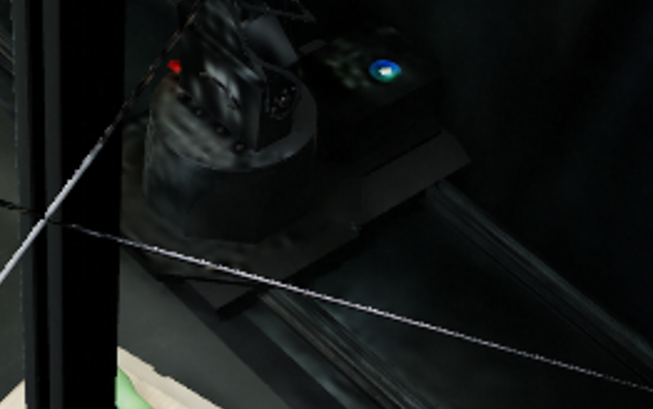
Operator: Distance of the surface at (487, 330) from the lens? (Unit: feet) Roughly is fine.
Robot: 4 ft
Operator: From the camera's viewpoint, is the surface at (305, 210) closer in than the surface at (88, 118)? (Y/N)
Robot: N
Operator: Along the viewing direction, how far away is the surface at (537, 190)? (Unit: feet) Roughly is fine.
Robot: 4 ft
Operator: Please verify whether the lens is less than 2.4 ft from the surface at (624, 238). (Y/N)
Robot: N
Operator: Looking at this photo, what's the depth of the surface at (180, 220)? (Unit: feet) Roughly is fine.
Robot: 4 ft
